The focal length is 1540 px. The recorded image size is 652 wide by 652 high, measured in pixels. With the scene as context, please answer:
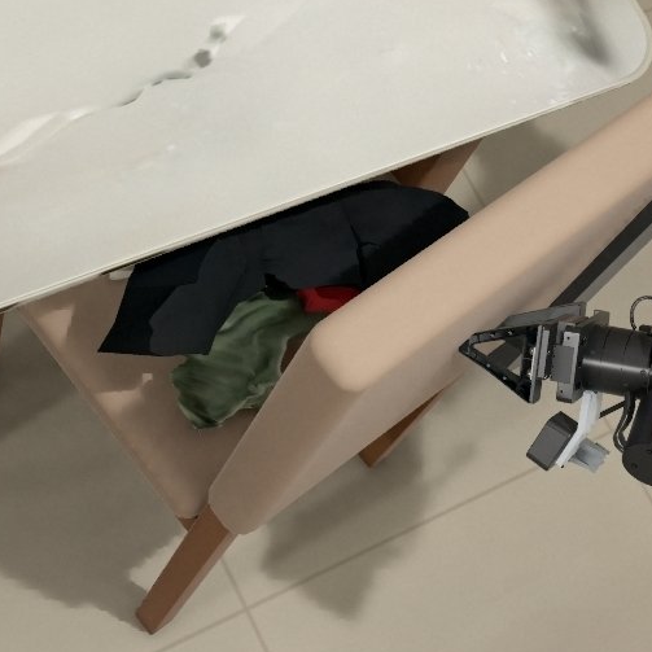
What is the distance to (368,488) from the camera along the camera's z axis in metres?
2.085

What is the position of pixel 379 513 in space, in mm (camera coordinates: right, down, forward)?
(72, 251, 2075)

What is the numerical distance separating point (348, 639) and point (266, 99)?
35.11 inches

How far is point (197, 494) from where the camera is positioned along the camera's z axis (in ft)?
4.997

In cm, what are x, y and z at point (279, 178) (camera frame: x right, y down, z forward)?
(-4.0, -12.7, 132.1)

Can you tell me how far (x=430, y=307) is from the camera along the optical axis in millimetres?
1113

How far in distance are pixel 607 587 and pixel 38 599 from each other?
0.764 metres

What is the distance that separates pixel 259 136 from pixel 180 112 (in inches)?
2.80

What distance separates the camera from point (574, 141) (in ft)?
7.823

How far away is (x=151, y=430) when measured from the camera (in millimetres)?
1533

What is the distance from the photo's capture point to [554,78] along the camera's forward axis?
1435 mm

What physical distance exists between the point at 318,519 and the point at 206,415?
58.0 centimetres

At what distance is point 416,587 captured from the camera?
204.9 cm

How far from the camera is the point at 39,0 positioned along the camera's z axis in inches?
52.28

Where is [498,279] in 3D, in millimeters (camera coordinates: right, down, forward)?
(128, -35, 1140)

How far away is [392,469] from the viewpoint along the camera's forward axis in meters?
2.103
